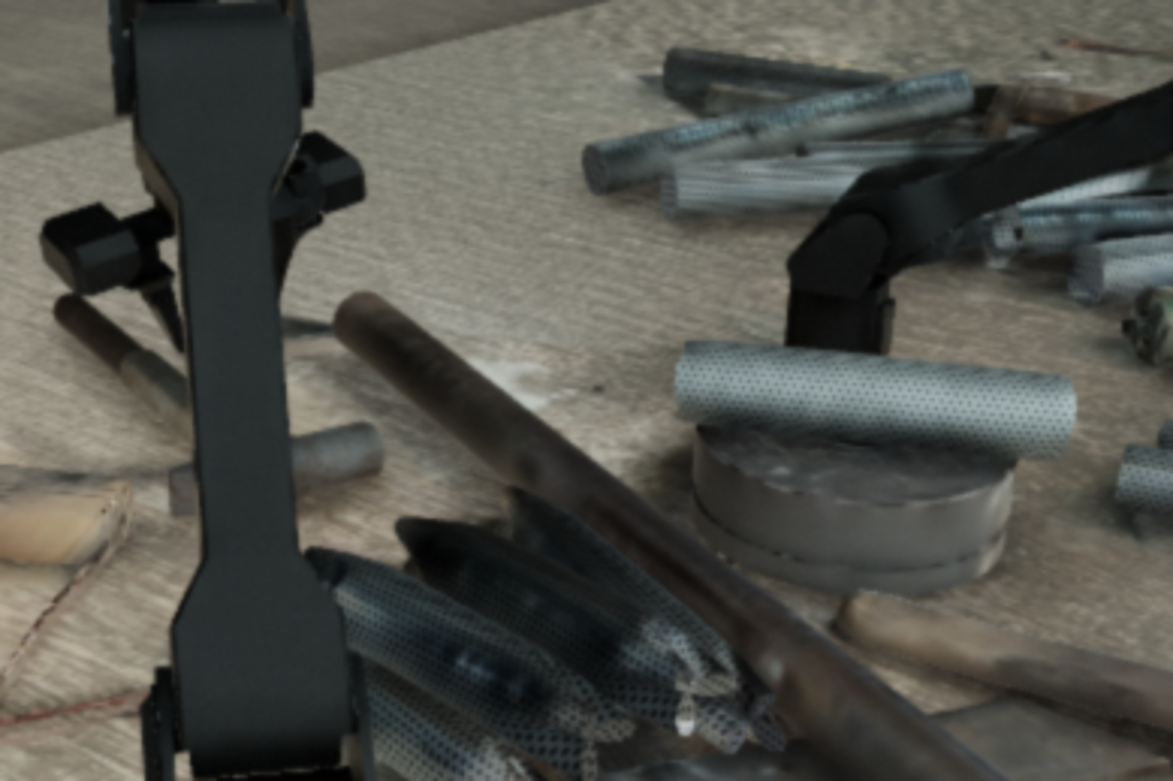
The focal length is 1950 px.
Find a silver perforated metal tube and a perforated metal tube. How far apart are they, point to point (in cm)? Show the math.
Silver perforated metal tube: at (882, 402), depth ≈ 109.9 cm
Perforated metal tube: at (649, 686), depth ≈ 90.8 cm
Offset in the image plane ≈ 20.4 cm
Depth offset = 109.9 - 90.8 = 19.1 cm
Distance = √(offset in the image plane² + depth offset²) = √(20.4² + 19.1²) = 27.9 cm
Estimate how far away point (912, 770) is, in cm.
86.1
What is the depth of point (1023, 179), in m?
1.253
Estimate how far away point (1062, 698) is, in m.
0.970
